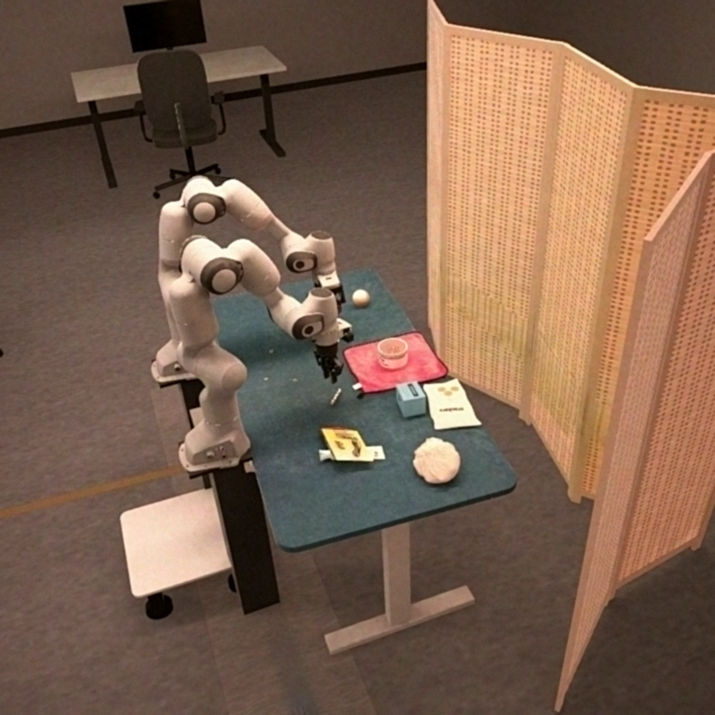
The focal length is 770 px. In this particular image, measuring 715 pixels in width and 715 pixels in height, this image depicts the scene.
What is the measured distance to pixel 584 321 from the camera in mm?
2821

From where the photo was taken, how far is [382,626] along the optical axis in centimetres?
274.3

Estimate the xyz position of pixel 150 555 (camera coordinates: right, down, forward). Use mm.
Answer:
(-767, 733, 2852)

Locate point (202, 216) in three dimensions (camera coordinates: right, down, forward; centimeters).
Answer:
(-48.8, -44.4, 242.1)

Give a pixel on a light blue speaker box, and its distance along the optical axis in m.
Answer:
(414, 396), 2.528 m

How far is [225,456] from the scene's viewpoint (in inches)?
94.14

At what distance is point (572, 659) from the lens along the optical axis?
242.6 cm

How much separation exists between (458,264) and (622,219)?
1.09 m

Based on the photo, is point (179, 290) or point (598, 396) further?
point (598, 396)

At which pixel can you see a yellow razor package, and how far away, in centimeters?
(345, 439), 244.9 centimeters

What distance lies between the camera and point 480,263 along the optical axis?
3.38 meters

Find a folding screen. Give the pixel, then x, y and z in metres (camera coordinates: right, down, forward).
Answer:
[528,309], at (0.735, -0.206, 3.312)

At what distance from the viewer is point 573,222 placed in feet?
9.11

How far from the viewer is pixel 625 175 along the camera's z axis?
2.38 m

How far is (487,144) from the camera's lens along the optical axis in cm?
306.5

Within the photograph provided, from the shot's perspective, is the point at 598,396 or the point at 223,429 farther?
the point at 598,396

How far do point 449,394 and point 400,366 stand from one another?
0.793ft

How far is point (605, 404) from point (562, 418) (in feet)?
1.04

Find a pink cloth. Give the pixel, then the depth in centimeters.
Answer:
(417, 364), 277.9 centimeters

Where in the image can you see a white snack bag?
(452, 414)

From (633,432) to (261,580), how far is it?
1421 millimetres

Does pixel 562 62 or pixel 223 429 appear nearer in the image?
pixel 223 429
